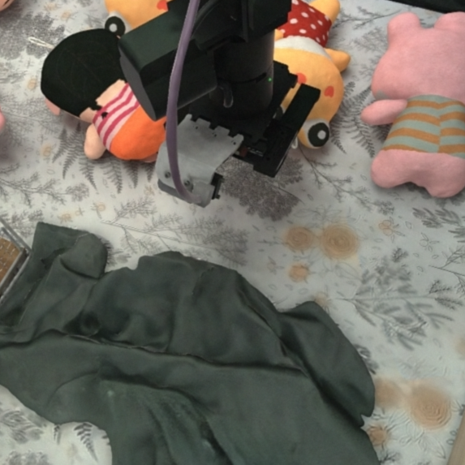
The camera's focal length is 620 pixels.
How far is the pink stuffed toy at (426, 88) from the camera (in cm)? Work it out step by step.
Actual span: about 16.7 cm
Endpoints: (426, 28), (426, 188)
Span in the image = 188 - 28 = 160 px
Distance from the camera = focal length * actual span / span in the image = 620 * 16.7 / 160 = 64.7 cm
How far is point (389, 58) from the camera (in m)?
0.664
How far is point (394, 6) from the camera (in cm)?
78.1
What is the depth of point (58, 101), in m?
0.719
